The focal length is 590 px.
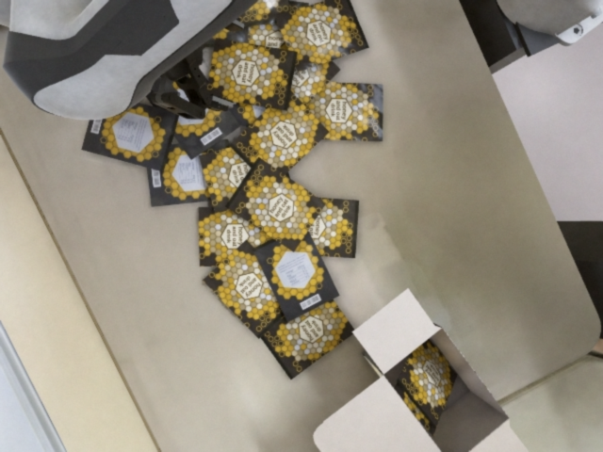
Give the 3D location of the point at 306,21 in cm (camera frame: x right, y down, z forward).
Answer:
(0.7, -25.9, 74.0)

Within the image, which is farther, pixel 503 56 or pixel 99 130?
pixel 503 56

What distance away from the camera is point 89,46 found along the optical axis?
35.4 cm

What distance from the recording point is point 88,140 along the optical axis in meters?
0.72

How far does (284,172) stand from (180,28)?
1.351 ft

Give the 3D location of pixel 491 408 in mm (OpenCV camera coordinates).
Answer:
(231, 222, 713)

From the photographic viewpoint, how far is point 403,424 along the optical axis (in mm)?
657

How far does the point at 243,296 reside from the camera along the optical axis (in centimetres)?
73.9

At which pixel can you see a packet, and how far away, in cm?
[252,84], 73.0 cm

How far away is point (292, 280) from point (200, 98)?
251 mm

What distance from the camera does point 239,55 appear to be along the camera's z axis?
73.3 centimetres

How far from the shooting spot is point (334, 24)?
2.456 feet

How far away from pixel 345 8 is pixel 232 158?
0.800 ft

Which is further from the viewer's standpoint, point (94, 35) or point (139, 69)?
point (139, 69)

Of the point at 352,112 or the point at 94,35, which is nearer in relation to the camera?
the point at 94,35

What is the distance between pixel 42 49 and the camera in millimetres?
377

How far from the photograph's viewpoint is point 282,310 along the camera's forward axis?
742 millimetres

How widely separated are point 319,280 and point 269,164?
0.16 meters
